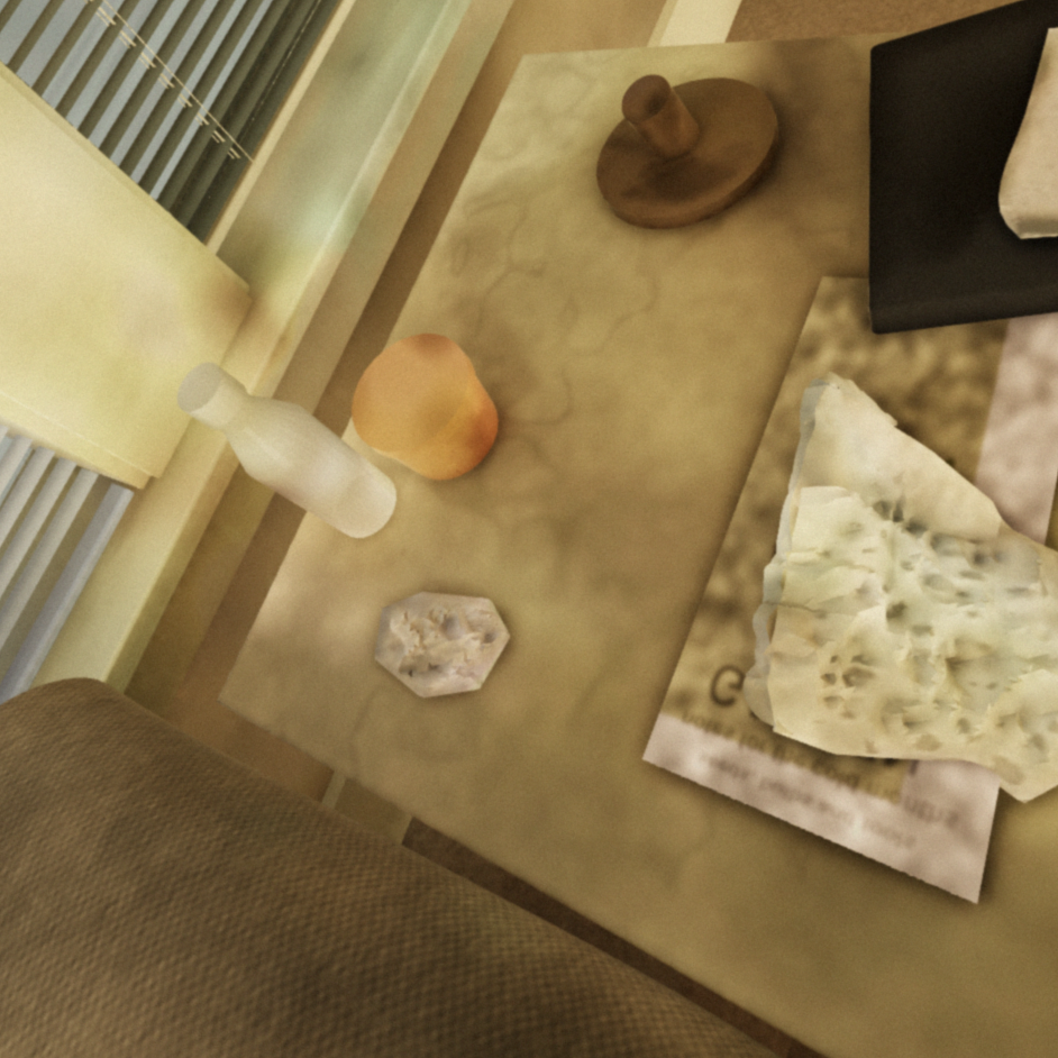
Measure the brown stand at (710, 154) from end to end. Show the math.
Physical size ~ 10.0 cm
Opposite edges: (601, 149), (773, 157)
Size in the image = sqrt((773 - 601)**2 + (157 - 149)**2) = 172 px
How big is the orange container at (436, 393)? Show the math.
Physical size ~ 8.2 cm
Opposite edges: (375, 358), (479, 462)
Size in the image = sqrt((479 - 375)**2 + (462 - 358)**2) = 147 px
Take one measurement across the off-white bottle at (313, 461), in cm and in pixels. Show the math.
Physical size ~ 4.2 cm
Opposite edges: (288, 498), (334, 433)
Size in the image = sqrt((334 - 288)**2 + (498 - 433)**2) = 80 px
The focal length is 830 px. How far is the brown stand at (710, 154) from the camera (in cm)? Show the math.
Distance from the camera = focal length * physical size / size in the image = 830 * 10.0 / 172 = 48.3 cm
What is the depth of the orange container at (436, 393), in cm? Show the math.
Distance from the camera = focal length * physical size / size in the image = 830 * 8.2 / 147 = 46.3 cm
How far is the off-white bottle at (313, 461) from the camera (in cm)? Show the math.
Distance from the camera = focal length * physical size / size in the image = 830 * 4.2 / 80 = 43.6 cm
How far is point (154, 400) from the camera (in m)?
0.61
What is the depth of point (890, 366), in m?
0.36
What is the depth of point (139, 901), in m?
0.34
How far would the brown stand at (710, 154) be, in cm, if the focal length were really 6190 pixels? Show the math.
Distance from the camera = focal length * physical size / size in the image = 6190 * 10.0 / 172 = 359.9 cm
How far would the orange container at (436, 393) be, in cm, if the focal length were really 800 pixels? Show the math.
Distance from the camera = focal length * physical size / size in the image = 800 * 8.2 / 147 = 44.6 cm
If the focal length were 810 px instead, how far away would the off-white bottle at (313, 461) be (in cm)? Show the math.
Distance from the camera = focal length * physical size / size in the image = 810 * 4.2 / 80 = 42.5 cm
